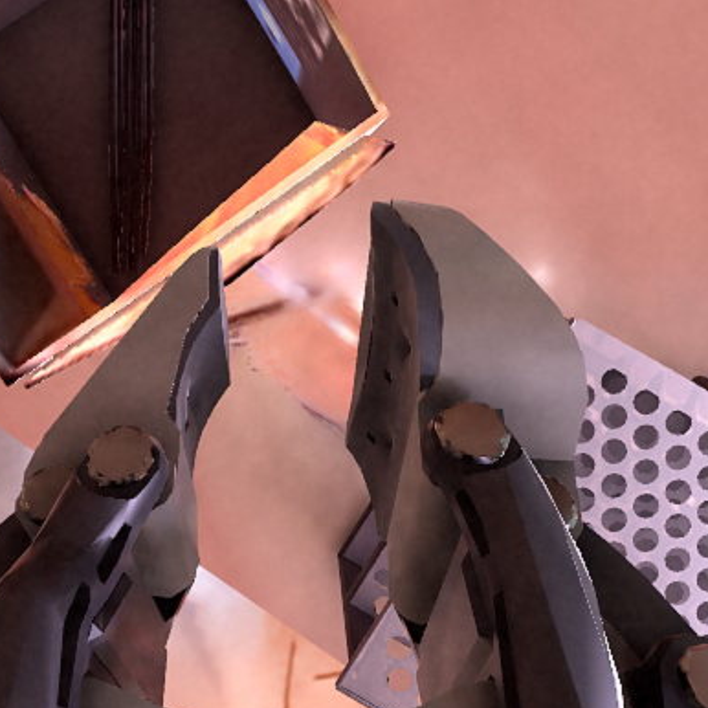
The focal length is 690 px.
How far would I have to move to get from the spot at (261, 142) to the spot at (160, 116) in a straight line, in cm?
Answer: 4 cm
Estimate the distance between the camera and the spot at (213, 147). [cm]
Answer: 28 cm
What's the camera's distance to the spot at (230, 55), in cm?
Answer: 27 cm
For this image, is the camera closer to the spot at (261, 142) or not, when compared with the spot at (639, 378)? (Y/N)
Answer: N
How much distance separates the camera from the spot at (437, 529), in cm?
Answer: 9 cm
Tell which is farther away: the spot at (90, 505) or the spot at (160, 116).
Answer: the spot at (160, 116)
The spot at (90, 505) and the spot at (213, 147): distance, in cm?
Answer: 23 cm
